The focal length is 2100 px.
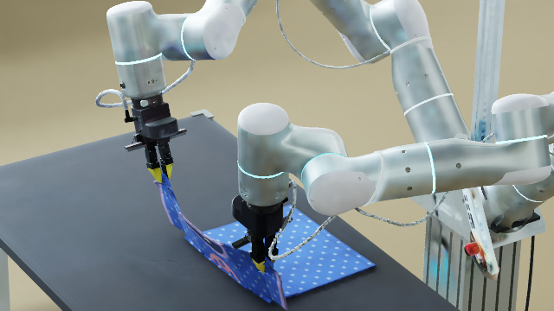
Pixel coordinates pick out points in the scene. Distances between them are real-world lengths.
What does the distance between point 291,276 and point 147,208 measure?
42.7cm

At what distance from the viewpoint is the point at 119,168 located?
4.831m

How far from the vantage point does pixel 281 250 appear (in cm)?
450.6

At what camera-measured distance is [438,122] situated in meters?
4.823

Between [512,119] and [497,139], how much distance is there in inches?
2.20

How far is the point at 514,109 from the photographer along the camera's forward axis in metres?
4.019

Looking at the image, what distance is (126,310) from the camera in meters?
4.295

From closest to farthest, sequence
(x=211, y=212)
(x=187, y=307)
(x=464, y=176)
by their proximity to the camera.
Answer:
(x=464, y=176) < (x=187, y=307) < (x=211, y=212)

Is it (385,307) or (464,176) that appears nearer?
(464,176)

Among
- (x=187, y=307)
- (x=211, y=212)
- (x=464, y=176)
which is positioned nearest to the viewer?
(x=464, y=176)

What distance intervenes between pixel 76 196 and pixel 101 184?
0.255ft

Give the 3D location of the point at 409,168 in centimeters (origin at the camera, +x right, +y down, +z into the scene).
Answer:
(25.1, 2.5, 397.3)

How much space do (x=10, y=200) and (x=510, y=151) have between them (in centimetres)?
124.4

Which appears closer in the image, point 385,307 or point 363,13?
point 385,307

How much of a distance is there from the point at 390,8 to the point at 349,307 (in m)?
0.869

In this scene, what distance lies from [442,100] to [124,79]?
2.696ft

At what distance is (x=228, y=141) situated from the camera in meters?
4.958

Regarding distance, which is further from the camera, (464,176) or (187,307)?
(187,307)

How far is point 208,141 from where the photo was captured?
4.955 metres

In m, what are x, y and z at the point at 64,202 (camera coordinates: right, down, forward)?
(-0.474, 0.105, 4.685)

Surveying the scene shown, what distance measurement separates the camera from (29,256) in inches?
176.35

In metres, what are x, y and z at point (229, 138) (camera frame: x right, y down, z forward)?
(-0.112, -0.040, 4.970)

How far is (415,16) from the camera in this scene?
4882 millimetres
